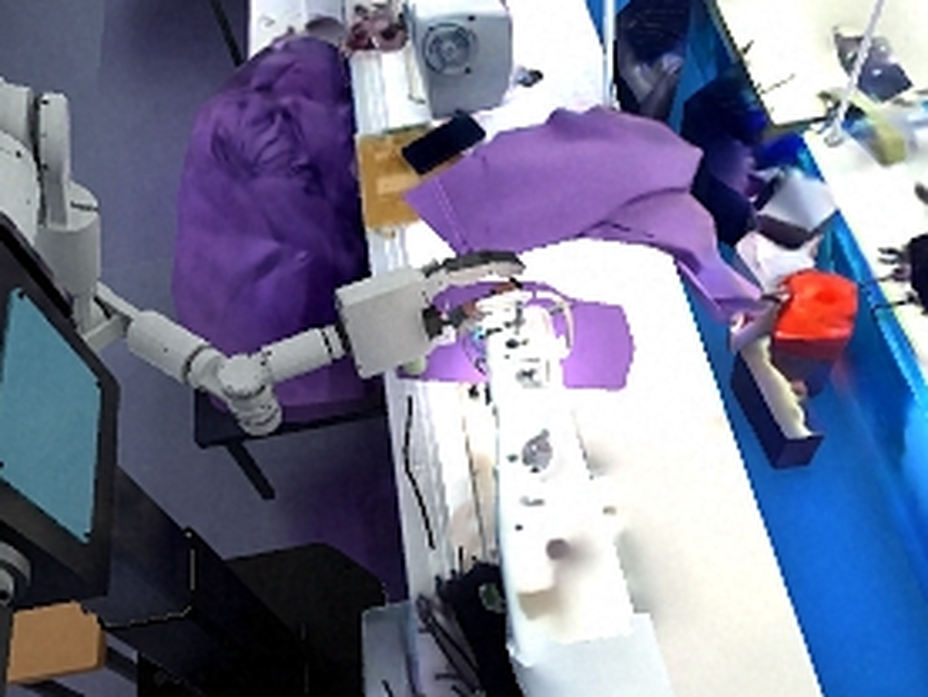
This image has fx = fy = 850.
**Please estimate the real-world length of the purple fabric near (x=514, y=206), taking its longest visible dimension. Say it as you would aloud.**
Forty-three centimetres

